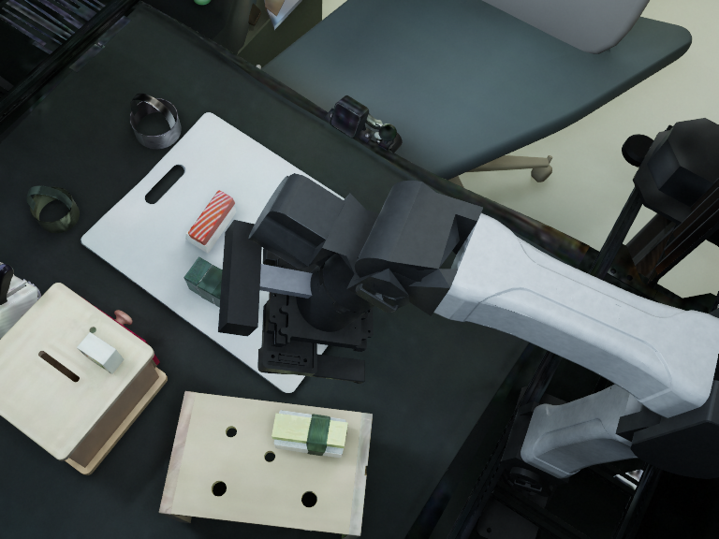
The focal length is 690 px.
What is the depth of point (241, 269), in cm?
55.4
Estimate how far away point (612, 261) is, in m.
0.98
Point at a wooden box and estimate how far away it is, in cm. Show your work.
Pixel: (80, 428)
Edge pixels: (24, 433), (123, 311)
Apparent size = √((123 − 24)² + (433 − 311)²) = 157 px
Actual size ≈ 17.6 cm
Depth = focal length × actual size / apparent size = 690 × 17.6 / 157 = 77.4 cm
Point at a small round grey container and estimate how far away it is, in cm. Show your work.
Pixel: (168, 111)
Edge pixels: (130, 121), (179, 121)
Apparent size = 179 − 130 = 49 px
Actual size ≈ 7.4 cm
Depth = focal length × actual size / apparent size = 690 × 7.4 / 49 = 104.2 cm
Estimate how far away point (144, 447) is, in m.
0.85
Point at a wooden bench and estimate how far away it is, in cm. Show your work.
Pixel: (255, 503)
Edge pixels: (171, 455), (365, 478)
Apparent size = √((365 − 171)² + (478 − 455)²) = 195 px
Actual size ≈ 20.6 cm
Depth = focal length × actual size / apparent size = 690 × 20.6 / 195 = 72.9 cm
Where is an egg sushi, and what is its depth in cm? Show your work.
Pixel: (316, 441)
Edge pixels: (273, 427), (345, 439)
Apparent size = √((345 − 273)² + (439 − 427)²) = 73 px
Actual size ≈ 7.5 cm
Depth = focal length × actual size / apparent size = 690 × 7.5 / 73 = 70.9 cm
